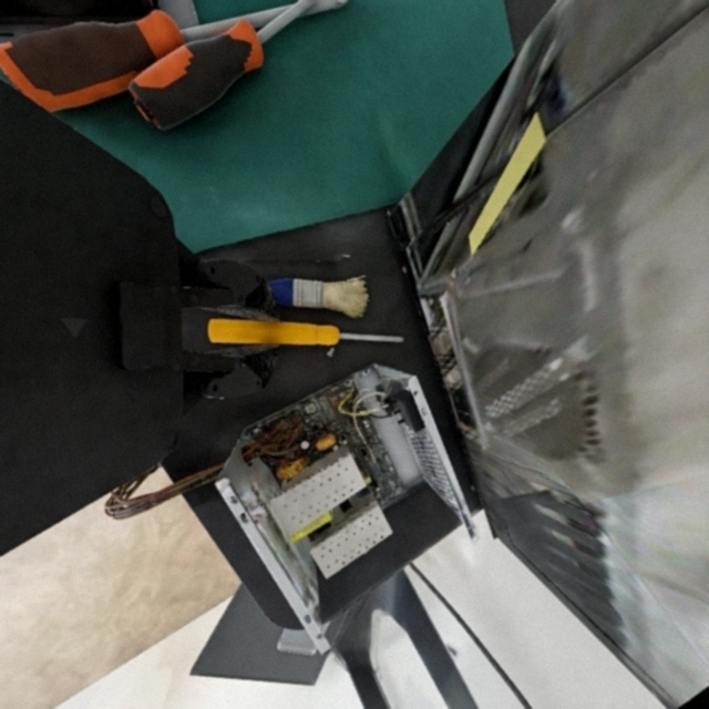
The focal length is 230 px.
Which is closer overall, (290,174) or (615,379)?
(615,379)

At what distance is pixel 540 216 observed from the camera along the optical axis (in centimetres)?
11.3

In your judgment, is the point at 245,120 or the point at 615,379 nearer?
the point at 615,379

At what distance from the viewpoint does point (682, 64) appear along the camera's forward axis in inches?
2.60

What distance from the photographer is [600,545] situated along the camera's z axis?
0.513 feet

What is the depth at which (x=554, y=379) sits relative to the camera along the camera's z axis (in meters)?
0.140

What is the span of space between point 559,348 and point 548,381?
2.6 centimetres

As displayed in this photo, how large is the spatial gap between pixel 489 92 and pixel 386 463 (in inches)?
10.87

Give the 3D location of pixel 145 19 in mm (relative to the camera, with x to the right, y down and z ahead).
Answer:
(-141, -226, 154)

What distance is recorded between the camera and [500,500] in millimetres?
252

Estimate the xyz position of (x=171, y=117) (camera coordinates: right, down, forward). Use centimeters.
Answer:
(-13.4, -17.3, 16.7)

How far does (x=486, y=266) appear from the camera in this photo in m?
0.152

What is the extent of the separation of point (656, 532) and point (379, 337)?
20.1 cm

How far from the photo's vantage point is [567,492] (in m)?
0.164

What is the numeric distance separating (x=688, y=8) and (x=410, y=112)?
0.224 meters

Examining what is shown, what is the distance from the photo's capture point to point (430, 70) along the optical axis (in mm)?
228

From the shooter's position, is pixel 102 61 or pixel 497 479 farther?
pixel 497 479
